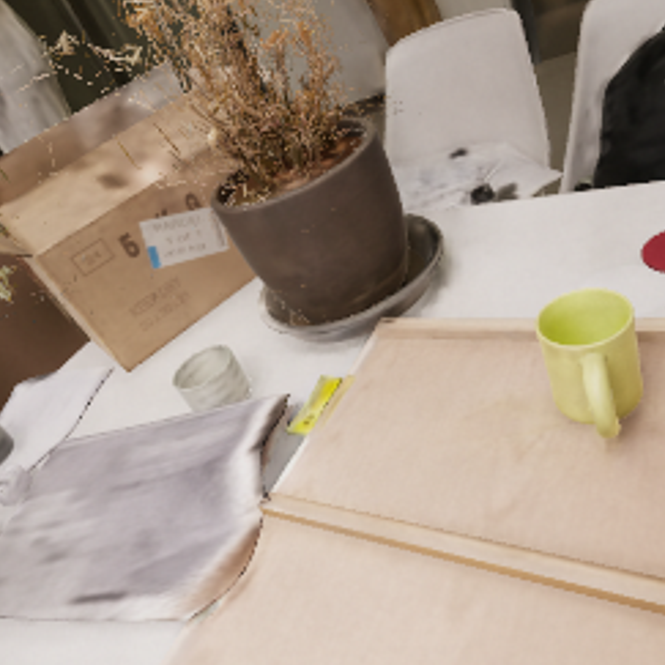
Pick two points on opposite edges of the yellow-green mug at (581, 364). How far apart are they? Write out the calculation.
Actual size ~ 7.0 cm
Endpoints: (547, 368), (637, 358)
Apparent size = sqrt((637 - 547)**2 + (368 - 358)**2) = 91 px
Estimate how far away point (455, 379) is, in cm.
63.7
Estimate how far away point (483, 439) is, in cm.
56.1
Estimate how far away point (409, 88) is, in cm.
163.1
